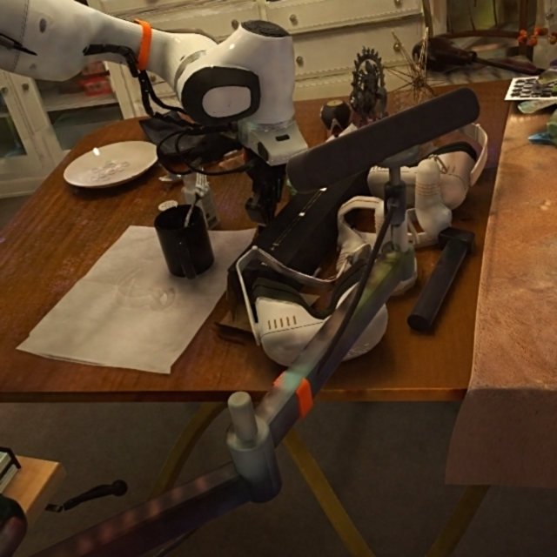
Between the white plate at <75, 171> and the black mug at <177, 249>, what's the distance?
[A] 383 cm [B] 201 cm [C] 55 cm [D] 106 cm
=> C
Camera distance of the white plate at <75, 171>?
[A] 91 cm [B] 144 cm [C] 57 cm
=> B
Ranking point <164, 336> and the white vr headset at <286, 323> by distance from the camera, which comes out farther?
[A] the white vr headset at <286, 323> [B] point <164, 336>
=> B
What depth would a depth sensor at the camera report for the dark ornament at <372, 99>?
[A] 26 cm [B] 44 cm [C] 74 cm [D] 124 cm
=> D
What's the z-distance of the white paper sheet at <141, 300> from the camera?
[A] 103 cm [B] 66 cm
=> A
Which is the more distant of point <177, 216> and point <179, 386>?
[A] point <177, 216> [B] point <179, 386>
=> A
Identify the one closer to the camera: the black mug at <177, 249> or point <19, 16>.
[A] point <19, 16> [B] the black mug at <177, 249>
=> A
